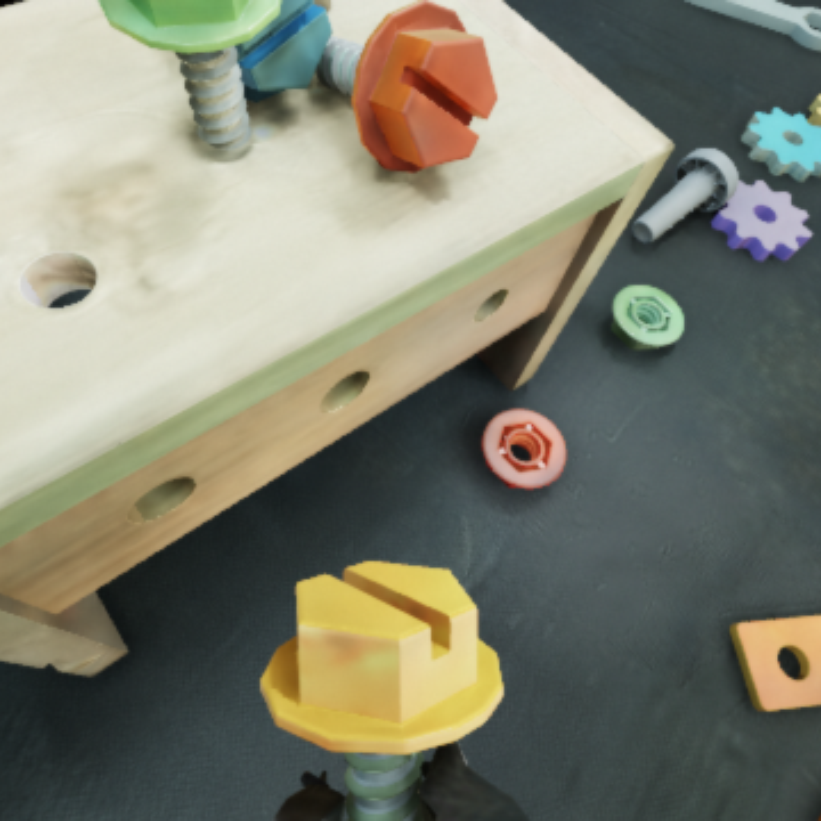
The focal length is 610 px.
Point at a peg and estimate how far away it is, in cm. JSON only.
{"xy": [717, 181], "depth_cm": 32.1}
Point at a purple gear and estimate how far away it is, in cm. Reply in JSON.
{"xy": [767, 224], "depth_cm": 32.9}
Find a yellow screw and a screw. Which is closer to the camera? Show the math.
Yellow screw: pixel (418, 651), depth ~ 7.5 cm
Screw: pixel (434, 94), depth ~ 12.8 cm
Depths: 7.5 < 12.8
Closer: yellow screw
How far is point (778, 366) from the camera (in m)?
0.30
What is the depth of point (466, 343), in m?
0.20
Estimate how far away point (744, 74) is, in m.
0.41
